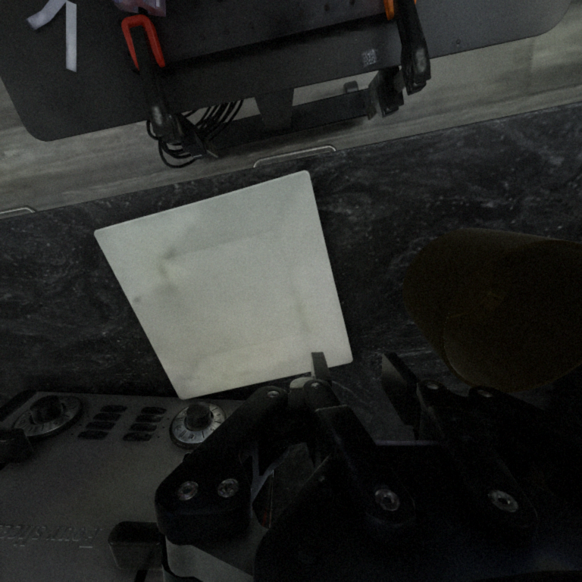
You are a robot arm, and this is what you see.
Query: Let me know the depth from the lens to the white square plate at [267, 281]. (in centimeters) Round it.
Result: around 25 centimetres
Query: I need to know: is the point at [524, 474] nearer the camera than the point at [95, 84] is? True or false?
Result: true
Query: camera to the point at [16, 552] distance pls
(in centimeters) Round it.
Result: around 17 centimetres
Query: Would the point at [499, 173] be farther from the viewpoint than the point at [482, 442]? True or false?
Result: true
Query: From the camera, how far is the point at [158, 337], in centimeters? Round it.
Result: around 26 centimetres
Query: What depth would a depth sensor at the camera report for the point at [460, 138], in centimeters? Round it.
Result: around 22 centimetres
